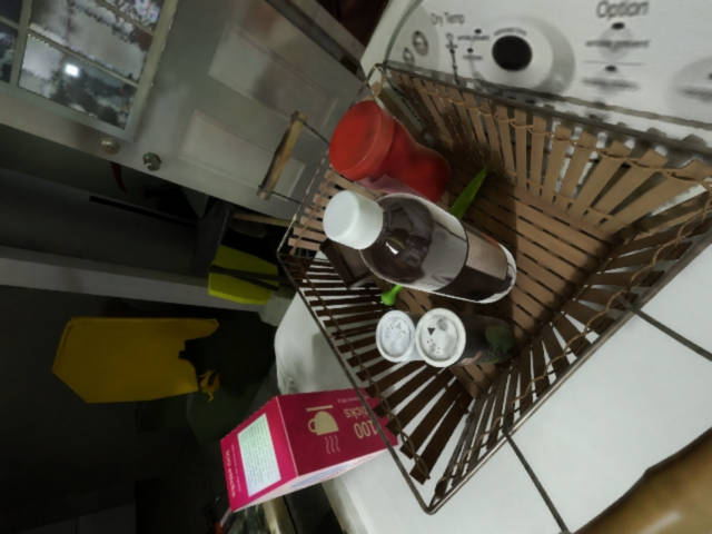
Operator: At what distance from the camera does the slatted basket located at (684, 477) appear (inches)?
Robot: Estimated at 4.1 in.
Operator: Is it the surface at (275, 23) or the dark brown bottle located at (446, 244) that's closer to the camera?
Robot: The dark brown bottle located at (446, 244), by the look of it.
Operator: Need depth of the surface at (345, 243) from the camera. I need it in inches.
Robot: It's about 7.0 in away.
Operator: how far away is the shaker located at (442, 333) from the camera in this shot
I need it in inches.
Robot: Close to 8.9 in.
